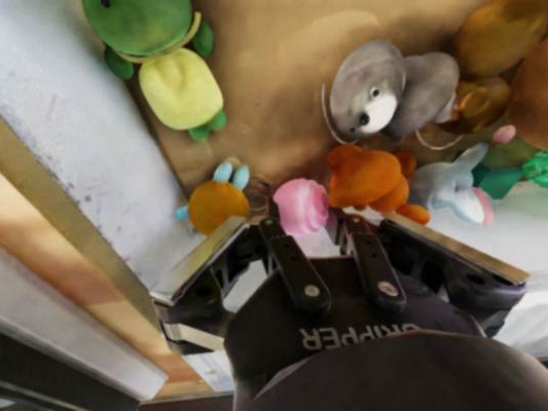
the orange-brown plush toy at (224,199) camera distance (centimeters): 14.0
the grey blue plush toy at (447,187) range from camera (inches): 6.1
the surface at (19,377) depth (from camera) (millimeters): 80
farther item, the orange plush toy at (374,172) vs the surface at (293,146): surface at (293,146)
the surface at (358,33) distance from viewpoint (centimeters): 11.6
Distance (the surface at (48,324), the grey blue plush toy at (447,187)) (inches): 9.1
